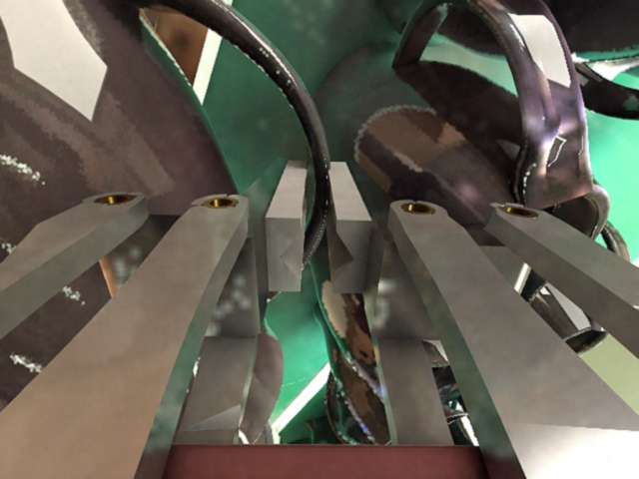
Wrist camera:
I need the actual distance from the spot at (156, 73) to the spot at (628, 45), not the on-screen one. [inches] No need to be exact. Digits only.
=> 7
Estimate how far from the lens the spot at (161, 9) is. [inches] No need to be exact. Digits only.
=> 4
So which is further, the spot at (475, 342) or the spot at (156, 73)?
=> spot at (156, 73)
